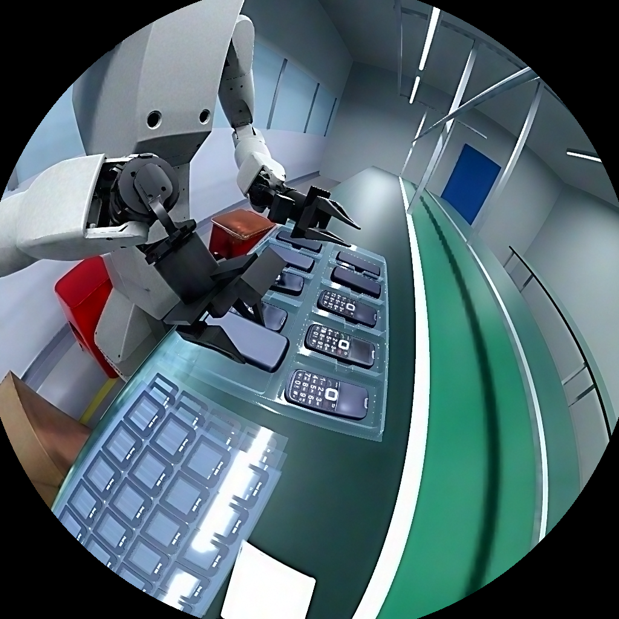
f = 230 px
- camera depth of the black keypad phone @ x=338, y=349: 351 millimetres.
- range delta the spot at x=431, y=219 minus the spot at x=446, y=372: 919 millimetres.
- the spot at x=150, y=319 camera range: 612 millimetres.
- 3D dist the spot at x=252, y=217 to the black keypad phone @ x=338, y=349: 1122 millimetres.
